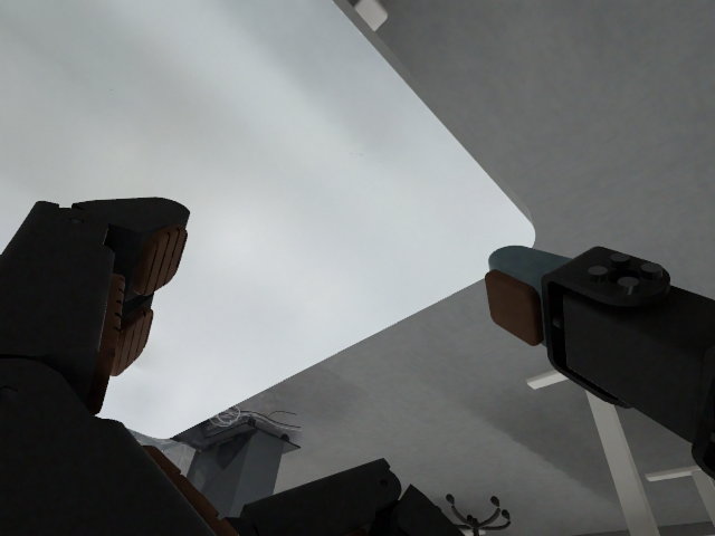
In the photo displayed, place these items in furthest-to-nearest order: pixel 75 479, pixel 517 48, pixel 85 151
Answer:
pixel 517 48 > pixel 85 151 > pixel 75 479

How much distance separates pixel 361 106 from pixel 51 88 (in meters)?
0.223

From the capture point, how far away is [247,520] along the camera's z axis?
0.338 ft

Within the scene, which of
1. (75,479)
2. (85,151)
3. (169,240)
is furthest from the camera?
(85,151)

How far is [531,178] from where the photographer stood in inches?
45.56

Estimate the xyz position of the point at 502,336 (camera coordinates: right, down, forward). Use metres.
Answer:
(0.572, 0.272, 1.671)

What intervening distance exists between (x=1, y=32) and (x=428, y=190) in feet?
1.019

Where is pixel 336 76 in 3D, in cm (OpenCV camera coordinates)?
(-1.4, -12.6, 27.8)

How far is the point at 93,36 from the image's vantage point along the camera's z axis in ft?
0.901

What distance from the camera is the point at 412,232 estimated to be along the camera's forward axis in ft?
1.206

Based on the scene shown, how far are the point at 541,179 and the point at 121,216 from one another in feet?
4.003

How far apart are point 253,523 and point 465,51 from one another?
3.414ft

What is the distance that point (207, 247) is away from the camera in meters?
0.404

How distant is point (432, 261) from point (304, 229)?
121 millimetres

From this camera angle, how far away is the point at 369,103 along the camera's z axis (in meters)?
0.289

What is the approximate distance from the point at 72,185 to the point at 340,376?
1.752 meters

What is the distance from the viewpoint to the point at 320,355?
0.521 meters

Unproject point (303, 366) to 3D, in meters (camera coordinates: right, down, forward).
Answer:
(-0.070, 0.127, 0.543)

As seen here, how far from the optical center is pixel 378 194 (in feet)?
1.124

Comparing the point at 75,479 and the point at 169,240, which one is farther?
the point at 169,240

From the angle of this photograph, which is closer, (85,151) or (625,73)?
(85,151)

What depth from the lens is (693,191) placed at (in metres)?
1.141

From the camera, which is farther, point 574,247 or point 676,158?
point 574,247
